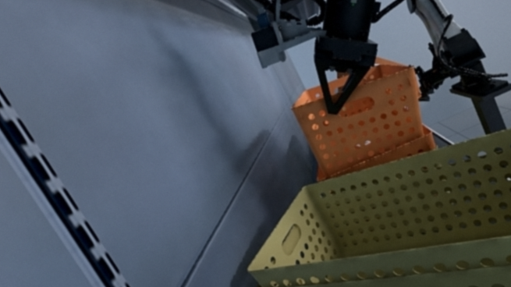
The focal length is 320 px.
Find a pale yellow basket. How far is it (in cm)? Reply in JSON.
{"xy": [388, 261], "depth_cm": 24.8}
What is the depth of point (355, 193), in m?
0.425
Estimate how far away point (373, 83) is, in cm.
41.4
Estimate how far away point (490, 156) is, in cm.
34.4
